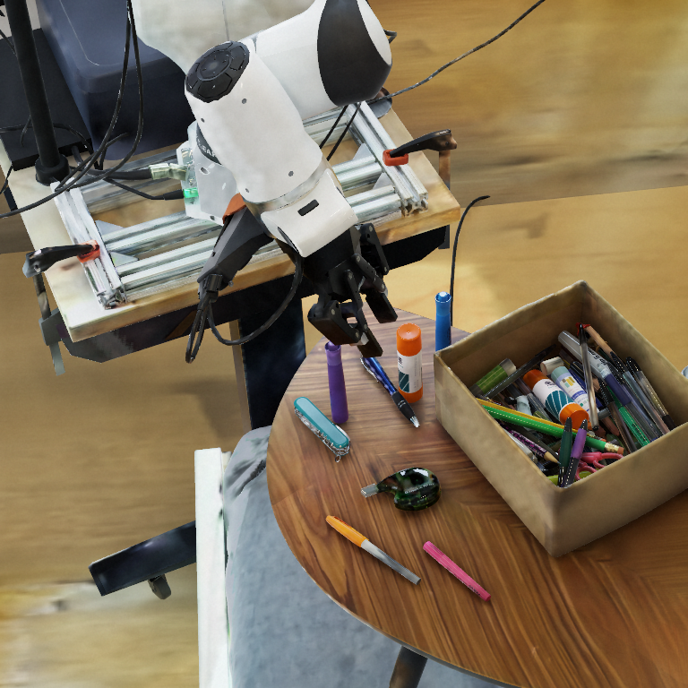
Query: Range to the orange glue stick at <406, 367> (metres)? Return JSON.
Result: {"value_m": 1.75}
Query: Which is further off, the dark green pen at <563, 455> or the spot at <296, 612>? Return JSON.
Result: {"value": "spot at <296, 612>"}
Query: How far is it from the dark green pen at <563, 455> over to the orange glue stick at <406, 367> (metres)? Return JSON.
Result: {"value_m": 0.21}
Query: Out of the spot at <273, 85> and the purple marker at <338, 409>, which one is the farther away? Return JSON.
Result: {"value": "purple marker at <338, 409>"}
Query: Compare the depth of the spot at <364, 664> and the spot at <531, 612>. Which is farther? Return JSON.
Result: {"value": "spot at <364, 664>"}
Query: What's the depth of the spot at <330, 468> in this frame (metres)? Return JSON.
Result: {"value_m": 1.73}
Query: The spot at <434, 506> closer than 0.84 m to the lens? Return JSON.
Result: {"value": false}
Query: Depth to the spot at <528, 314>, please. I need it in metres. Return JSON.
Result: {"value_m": 1.75}
